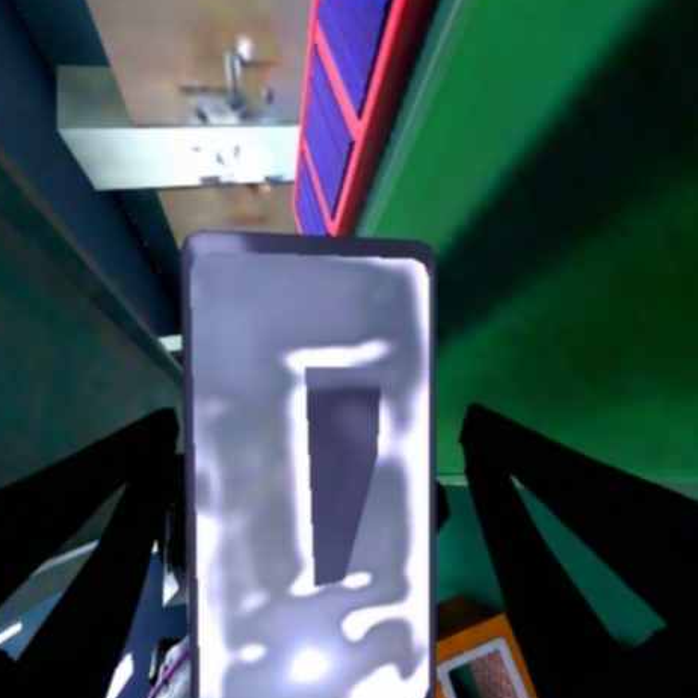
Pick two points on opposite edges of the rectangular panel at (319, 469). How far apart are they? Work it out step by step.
True size: about 8.5 cm
Endpoints: (184, 469), (436, 469)
Size in the image = 436 - 184 = 252 px
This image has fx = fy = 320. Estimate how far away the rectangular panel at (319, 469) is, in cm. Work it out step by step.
Distance = focal length * true size / size in the image = 320 * 8.5 / 252 = 10.8 cm
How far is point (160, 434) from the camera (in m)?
0.090
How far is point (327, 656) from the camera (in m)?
0.108
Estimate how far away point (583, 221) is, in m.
0.210
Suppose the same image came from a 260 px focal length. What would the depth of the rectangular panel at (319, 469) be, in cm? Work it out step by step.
Distance = focal length * true size / size in the image = 260 * 8.5 / 252 = 8.8 cm
